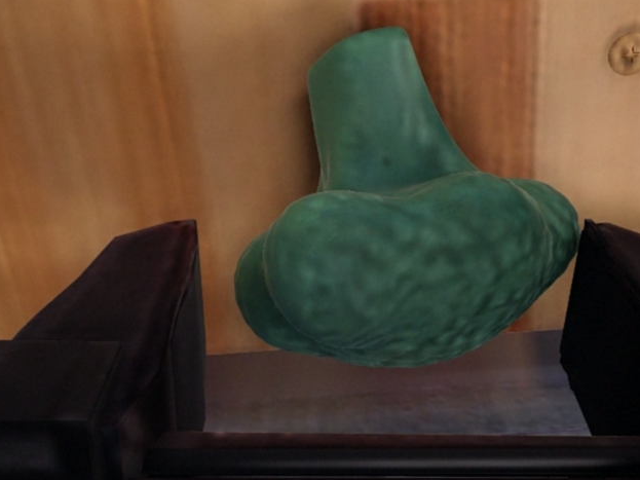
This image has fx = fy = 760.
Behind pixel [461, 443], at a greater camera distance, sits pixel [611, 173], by 6.1cm.
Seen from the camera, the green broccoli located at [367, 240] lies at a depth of 9.2cm.
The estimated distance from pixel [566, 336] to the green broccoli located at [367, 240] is 4.1cm.
